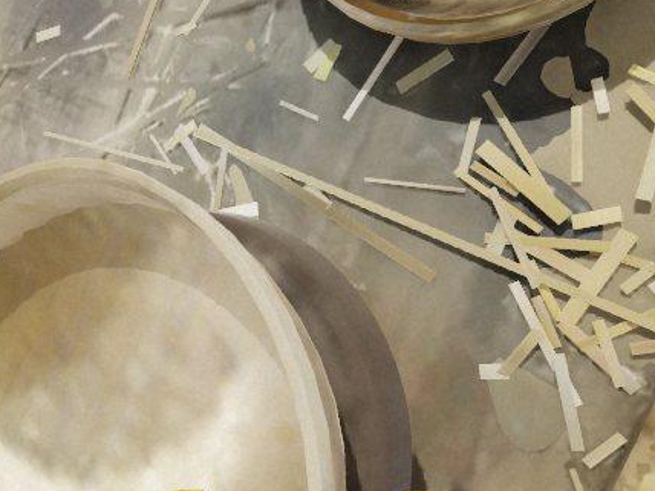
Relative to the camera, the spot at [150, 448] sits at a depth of 153 mm.
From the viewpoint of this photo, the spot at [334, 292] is 160 mm away.
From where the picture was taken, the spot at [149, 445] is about 154 mm away.
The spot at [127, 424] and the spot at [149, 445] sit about 10 mm from each other.
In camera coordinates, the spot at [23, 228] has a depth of 170 mm.
